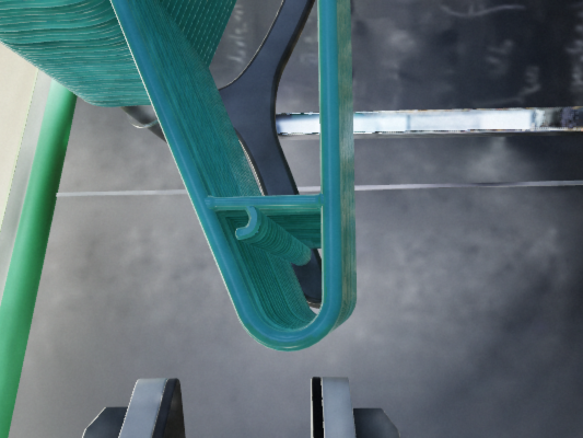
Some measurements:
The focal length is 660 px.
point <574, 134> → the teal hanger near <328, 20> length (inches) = 19
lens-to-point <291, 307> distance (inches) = 16
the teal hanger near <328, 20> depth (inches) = 11
